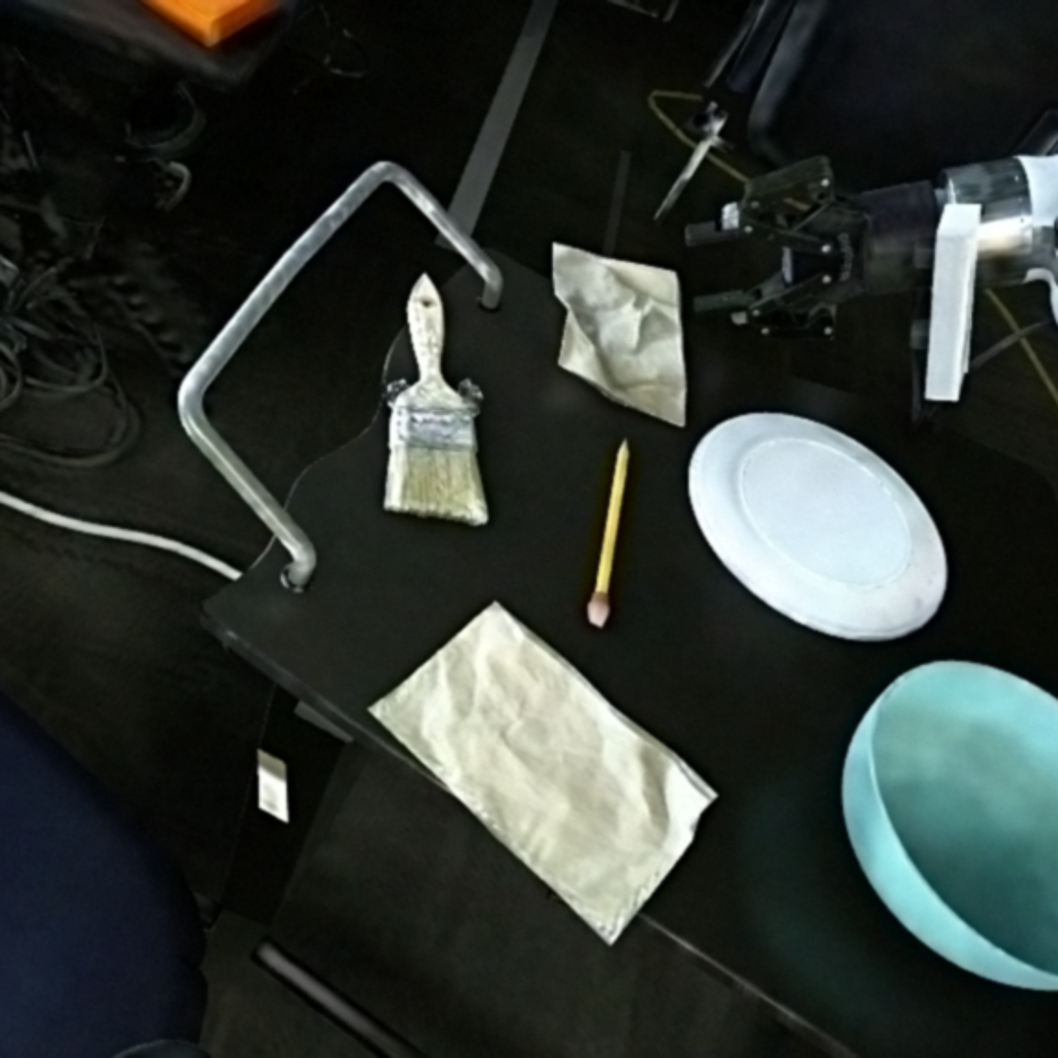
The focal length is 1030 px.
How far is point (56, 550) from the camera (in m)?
1.336
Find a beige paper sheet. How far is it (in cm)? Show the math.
Location: (539, 739)
Opposite edges: (436, 654), (667, 872)
Size in pixels = sqrt((667 - 436)**2 + (872 - 654)**2) = 318 px
Real size ~ 16.3 cm
Distance from the camera = focal length * real size / size in pixels = 1030 * 16.3 / 318 = 52.8 cm
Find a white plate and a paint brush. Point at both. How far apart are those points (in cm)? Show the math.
White plate: at (867, 550), depth ~ 69.1 cm
Paint brush: at (432, 461), depth ~ 63.8 cm
Offset across the image ~ 29.6 cm
Depth offset = 69.1 - 63.8 = 5.3 cm
Distance = sqrt(offset across the image**2 + depth offset**2) = sqrt(29.6**2 + 5.3**2) = 30.1 cm
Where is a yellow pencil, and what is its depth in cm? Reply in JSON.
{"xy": [597, 603], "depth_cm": 60.5}
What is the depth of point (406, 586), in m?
0.592
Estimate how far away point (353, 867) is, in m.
1.191
